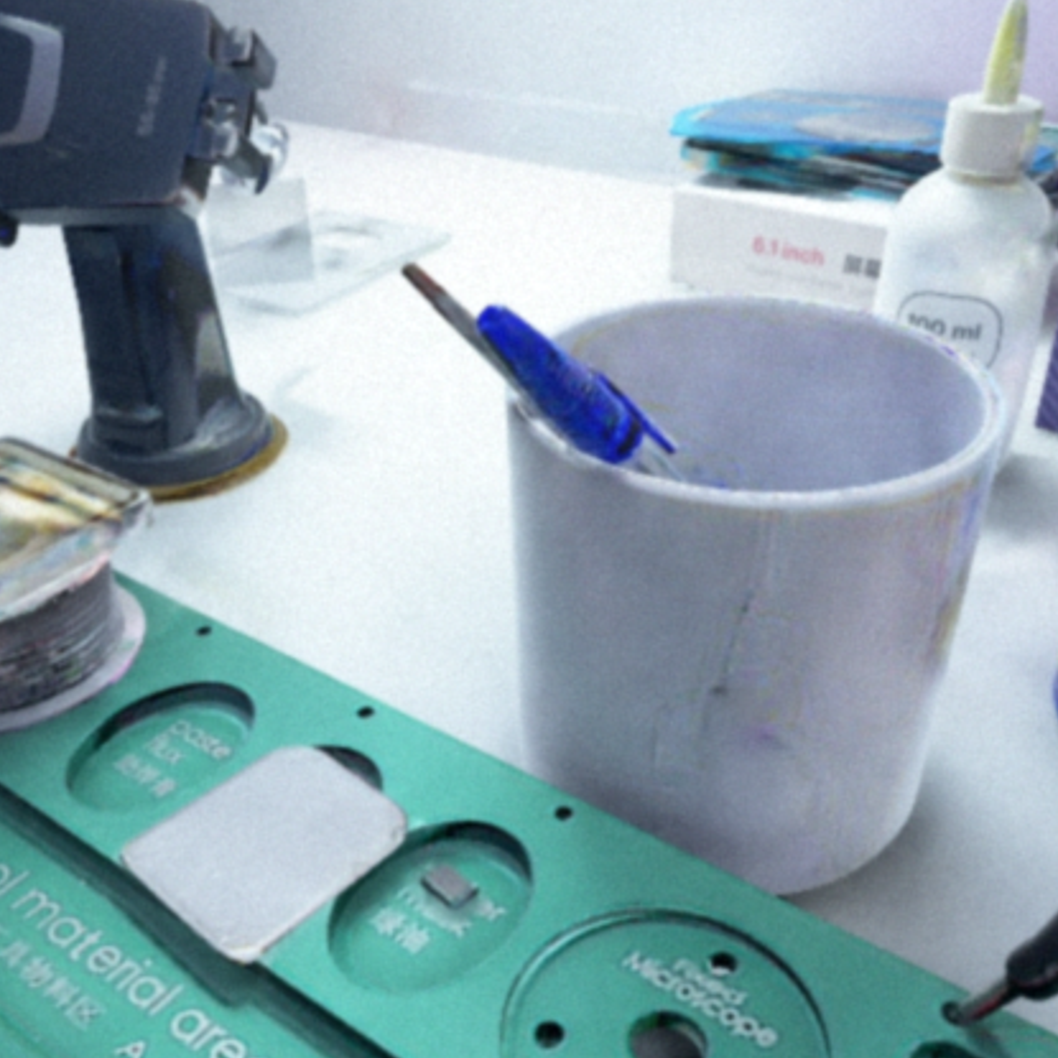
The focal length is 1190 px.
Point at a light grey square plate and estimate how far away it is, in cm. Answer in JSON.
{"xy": [220, 847], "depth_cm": 20.1}
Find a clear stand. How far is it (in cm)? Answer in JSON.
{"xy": [263, 263], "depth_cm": 48.5}
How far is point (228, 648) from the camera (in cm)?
25.0
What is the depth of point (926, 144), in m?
0.44
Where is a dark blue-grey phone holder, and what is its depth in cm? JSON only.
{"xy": [24, 72], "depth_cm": 28.7}
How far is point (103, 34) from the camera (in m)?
0.28
